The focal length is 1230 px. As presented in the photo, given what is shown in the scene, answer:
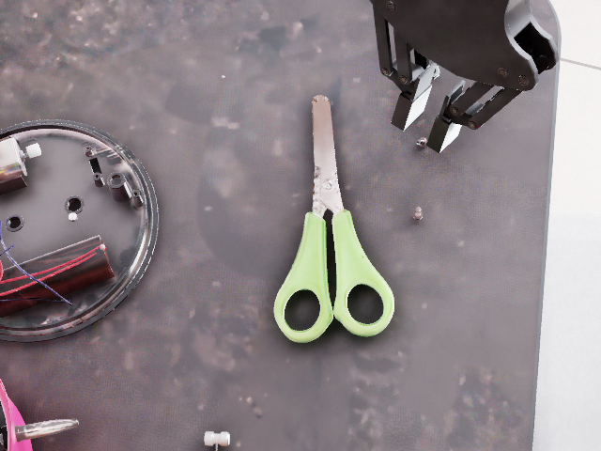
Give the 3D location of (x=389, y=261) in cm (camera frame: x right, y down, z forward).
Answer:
(4.3, 1.7, 59.3)

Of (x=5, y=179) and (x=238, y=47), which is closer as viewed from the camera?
(x=5, y=179)

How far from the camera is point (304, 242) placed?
0.592 metres

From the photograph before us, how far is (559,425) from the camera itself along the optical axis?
3.184 ft

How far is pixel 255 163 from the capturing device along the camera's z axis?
0.619 m

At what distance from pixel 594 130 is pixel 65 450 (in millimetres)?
983

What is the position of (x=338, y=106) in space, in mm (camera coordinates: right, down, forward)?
(19, -61, 629)

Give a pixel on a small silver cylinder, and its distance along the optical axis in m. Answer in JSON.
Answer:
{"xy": [224, 436], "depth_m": 0.557}

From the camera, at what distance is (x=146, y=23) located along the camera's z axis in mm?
657

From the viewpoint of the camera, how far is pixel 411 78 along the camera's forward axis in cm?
58.0

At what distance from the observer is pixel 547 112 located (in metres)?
0.620

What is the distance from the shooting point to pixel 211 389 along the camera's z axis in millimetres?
573

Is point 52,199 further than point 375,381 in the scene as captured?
Yes

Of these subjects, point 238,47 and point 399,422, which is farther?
point 238,47

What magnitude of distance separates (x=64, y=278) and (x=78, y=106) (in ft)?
0.339

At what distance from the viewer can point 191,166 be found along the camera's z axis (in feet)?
2.036

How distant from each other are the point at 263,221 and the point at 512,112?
13.7 centimetres

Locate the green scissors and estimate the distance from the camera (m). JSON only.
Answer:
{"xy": [312, 272], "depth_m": 0.586}

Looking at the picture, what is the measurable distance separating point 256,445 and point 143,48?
0.222 meters
